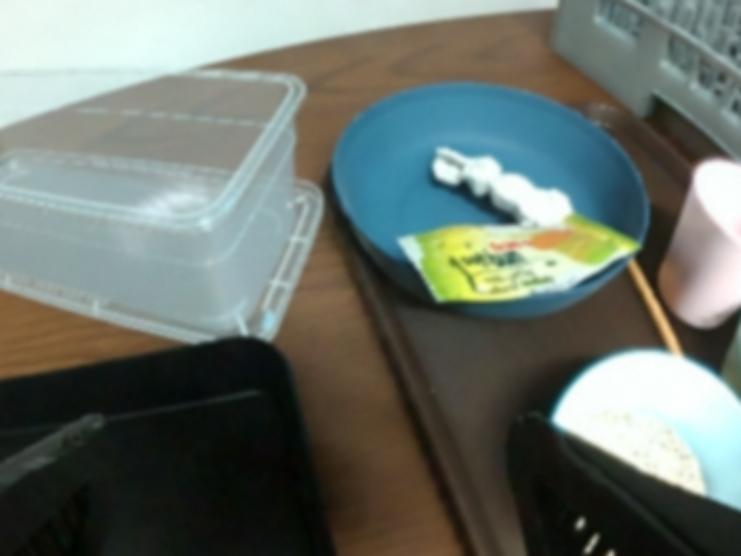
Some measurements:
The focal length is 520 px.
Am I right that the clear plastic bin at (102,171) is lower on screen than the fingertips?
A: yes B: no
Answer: B: no
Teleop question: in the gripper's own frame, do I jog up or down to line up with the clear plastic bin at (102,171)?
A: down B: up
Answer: A: down
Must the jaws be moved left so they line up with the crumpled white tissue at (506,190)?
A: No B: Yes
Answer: A: No
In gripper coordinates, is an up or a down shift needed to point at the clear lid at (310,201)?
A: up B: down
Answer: B: down
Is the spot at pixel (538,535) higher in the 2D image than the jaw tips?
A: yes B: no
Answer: B: no
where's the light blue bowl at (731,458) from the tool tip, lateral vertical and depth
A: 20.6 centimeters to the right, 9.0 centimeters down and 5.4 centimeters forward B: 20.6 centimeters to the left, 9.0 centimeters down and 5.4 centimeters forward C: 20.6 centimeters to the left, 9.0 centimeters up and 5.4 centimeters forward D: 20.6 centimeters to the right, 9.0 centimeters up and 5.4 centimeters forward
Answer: A: 20.6 centimeters to the right, 9.0 centimeters down and 5.4 centimeters forward
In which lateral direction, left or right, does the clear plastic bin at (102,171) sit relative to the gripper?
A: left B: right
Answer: A: left
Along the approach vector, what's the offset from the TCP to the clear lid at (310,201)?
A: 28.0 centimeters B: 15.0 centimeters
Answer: A: 28.0 centimeters
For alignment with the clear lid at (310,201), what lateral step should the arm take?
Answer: 0.2 centimeters to the left
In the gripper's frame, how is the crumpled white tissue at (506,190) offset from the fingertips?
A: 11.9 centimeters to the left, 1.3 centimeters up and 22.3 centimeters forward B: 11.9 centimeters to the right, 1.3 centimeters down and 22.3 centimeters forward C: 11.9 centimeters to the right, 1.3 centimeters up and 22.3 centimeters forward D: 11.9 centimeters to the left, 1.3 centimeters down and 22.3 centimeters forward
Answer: B: 11.9 centimeters to the right, 1.3 centimeters down and 22.3 centimeters forward
